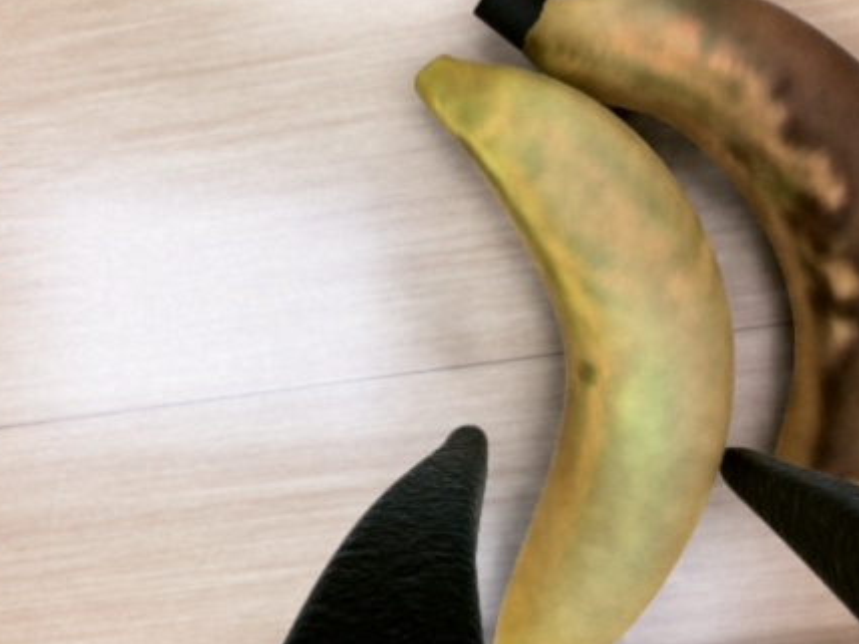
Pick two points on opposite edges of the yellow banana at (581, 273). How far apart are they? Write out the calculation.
Actual span ≈ 12.4 cm
Opposite edges: (557, 80), (626, 629)
Apparent span = √((626 − 557)² + (629 − 80)²) = 553 px
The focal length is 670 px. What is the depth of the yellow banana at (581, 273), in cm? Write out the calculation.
Depth = focal length × actual span ÷ apparent span = 670 × 12.4 ÷ 553 = 15.0 cm
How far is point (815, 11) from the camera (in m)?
0.165
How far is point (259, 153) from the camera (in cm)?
17.6
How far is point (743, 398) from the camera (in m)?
0.179
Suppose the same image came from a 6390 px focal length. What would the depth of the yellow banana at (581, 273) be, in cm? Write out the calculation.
Depth = focal length × actual span ÷ apparent span = 6390 × 12.4 ÷ 553 = 143.3 cm
